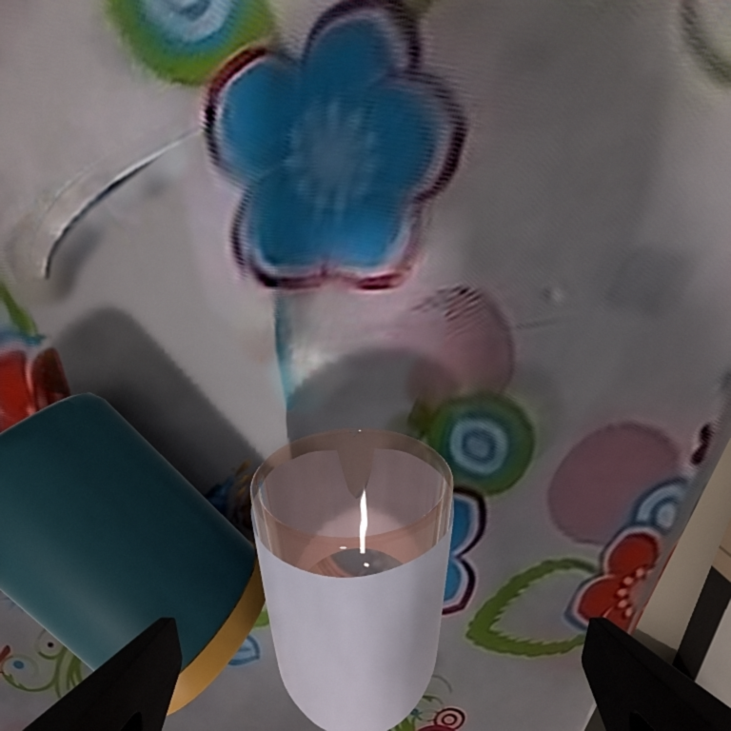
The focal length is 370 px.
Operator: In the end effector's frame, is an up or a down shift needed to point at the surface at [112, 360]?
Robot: up
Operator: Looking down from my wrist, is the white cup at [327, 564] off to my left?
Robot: yes
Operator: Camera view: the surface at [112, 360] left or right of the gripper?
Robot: left
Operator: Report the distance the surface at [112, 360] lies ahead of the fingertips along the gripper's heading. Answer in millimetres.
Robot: 87 millimetres
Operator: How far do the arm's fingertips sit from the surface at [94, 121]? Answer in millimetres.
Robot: 183 millimetres
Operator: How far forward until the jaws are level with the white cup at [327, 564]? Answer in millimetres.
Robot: 19 millimetres
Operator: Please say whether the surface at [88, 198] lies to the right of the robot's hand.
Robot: no
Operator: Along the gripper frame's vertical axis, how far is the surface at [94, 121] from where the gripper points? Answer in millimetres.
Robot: up 127 millimetres
